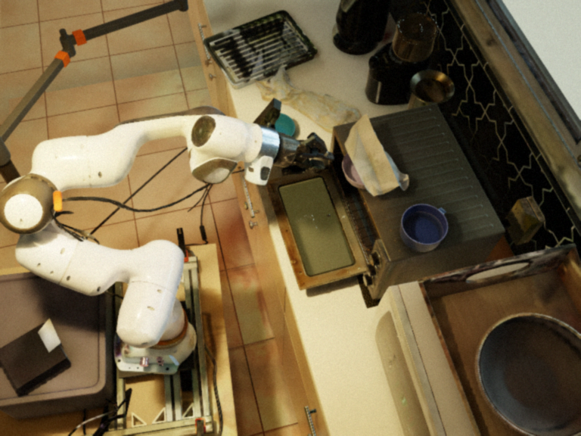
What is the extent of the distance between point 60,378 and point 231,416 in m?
0.45

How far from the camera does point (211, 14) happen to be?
2149 mm

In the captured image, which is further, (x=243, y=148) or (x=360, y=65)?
(x=360, y=65)

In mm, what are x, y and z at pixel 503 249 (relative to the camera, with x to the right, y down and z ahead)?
(605, 89, 1699)

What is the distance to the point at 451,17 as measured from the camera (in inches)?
68.54

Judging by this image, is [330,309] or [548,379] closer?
[548,379]

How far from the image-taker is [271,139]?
1.30 meters

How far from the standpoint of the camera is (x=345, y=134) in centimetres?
157.3

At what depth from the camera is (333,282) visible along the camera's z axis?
64.41 inches

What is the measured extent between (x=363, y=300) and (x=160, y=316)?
57.3 cm

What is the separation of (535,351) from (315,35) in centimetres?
134.3

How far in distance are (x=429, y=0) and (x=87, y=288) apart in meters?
1.33

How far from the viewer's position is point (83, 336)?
1493 mm

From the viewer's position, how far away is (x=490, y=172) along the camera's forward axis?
5.630 feet

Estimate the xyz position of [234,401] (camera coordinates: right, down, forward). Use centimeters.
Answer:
(-22.1, 73.0, 238.1)

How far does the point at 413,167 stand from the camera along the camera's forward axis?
1525 mm

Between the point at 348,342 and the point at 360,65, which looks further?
the point at 360,65
